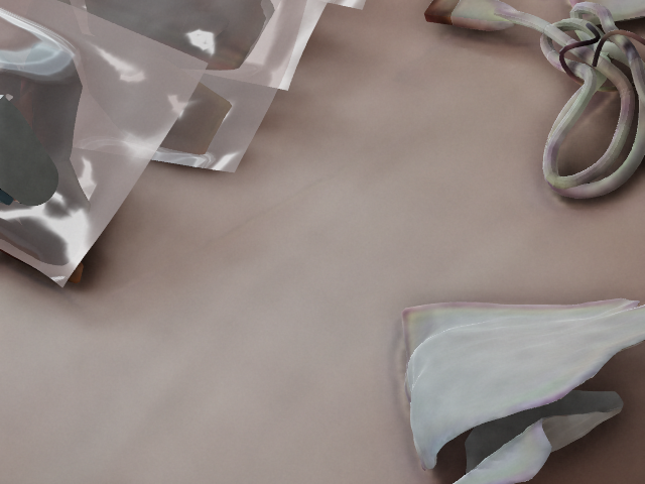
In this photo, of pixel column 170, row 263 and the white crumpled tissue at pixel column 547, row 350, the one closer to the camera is the white crumpled tissue at pixel column 547, row 350.
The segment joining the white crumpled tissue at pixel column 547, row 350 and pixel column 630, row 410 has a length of 0.04 m.
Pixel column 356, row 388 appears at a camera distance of 0.56 m.
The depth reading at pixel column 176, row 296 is 0.61 m.
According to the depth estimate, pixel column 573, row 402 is 0.53 m from the camera.
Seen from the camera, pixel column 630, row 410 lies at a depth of 0.53 m.
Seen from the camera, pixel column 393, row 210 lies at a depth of 0.61 m.
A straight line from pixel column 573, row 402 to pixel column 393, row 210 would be 0.12 m long.
